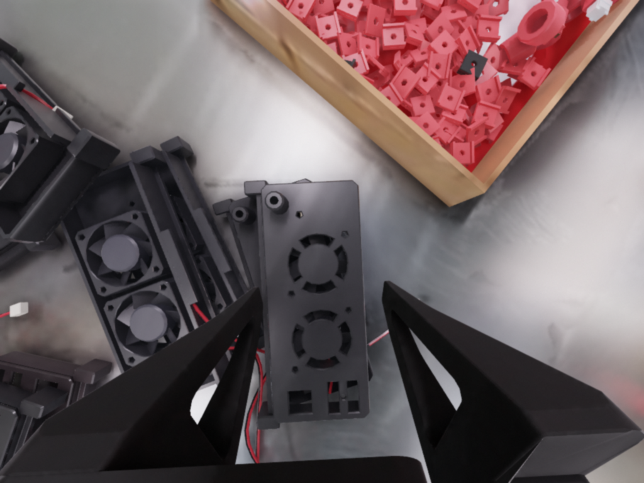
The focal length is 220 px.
dist the spot at pixel (82,121) to the black plastic housing near (278,209), in inches? Just the number.

6.4

distance from camera to the black plastic housing near (278,209), in inches? Just the number.

4.3

Estimate how far from the lens the spot at pixel (162,276) is. (Unit: inches) Just the number.

5.3

